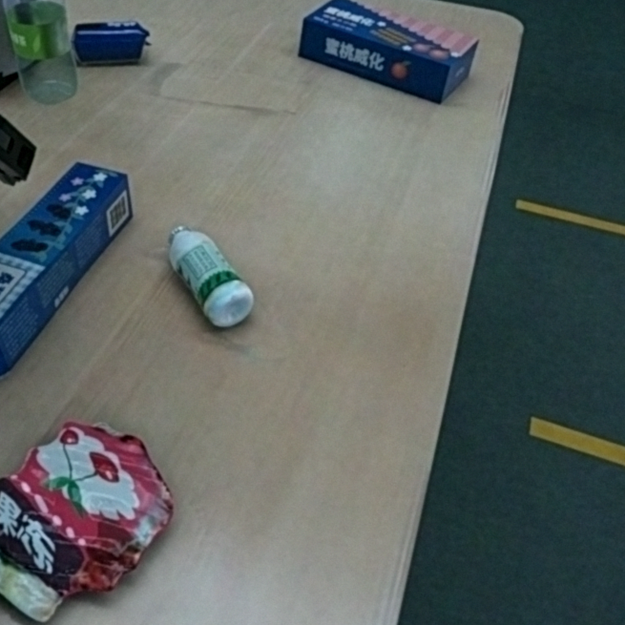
From the viewpoint of this photo, the blue cookie package @ (73, 212) is 53.9 centimeters away.
Along the camera's viewing axis, the spot at pixel (283, 39) is 92.3 centimeters out.
The spot at pixel (115, 478) is at a depth of 39.5 centimeters.
Comparing the spot at pixel (455, 17) and the spot at pixel (246, 350), the smaller distance from the camera belongs to the spot at pixel (246, 350).
Straight-line distance, the spot at pixel (114, 392) to the blue cookie package @ (73, 212): 16.8 centimeters.
The actual distance between the spot at pixel (115, 478) and the spot at pixel (283, 39) is close to 72.2 centimeters.
Comparing the spot at pixel (233, 81) with the spot at pixel (114, 392), the object at greater depth is the spot at pixel (233, 81).
